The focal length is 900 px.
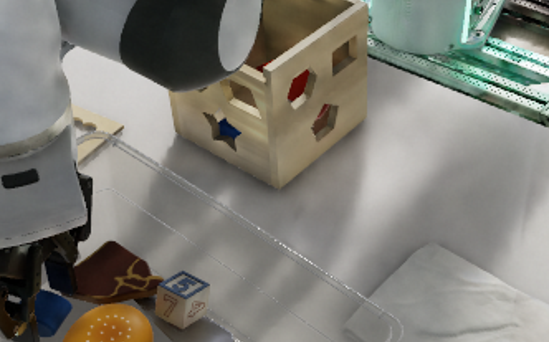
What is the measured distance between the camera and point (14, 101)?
56.0cm

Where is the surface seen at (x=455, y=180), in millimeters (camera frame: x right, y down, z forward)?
(178, 10, 871)

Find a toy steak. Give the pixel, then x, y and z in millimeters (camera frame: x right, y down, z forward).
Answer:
(103, 270), at (-142, 84, 793)

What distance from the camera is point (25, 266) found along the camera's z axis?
685 mm

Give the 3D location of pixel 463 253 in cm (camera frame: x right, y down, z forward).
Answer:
(17.1, 7.5, 80.1)

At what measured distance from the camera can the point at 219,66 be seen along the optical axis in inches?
22.54

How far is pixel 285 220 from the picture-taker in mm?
846

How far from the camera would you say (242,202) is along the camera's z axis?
2.846 ft

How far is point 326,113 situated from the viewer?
94.7cm

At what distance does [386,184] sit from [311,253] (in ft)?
0.373

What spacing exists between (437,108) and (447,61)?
227 mm

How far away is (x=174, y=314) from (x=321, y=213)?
0.180 m

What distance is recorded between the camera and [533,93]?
110.6 cm

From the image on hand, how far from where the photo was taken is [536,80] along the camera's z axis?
1147 millimetres

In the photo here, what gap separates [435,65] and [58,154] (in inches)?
26.62
